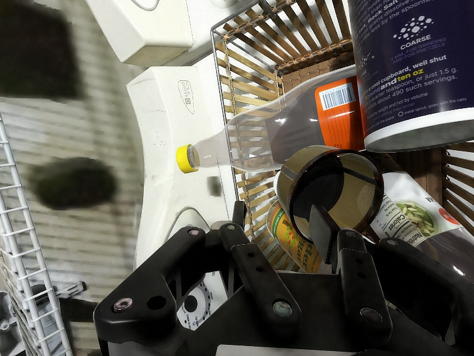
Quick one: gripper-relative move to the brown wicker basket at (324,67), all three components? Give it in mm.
The move is 77 mm to the right, 121 mm up and 179 mm forward.
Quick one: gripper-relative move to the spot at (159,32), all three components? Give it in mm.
The move is 171 mm to the left, 194 mm up and 308 mm forward.
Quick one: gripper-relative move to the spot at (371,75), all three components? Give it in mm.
The move is 68 mm to the right, 95 mm up and 34 mm forward.
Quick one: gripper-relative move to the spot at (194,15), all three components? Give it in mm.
The move is 115 mm to the left, 227 mm up and 331 mm forward.
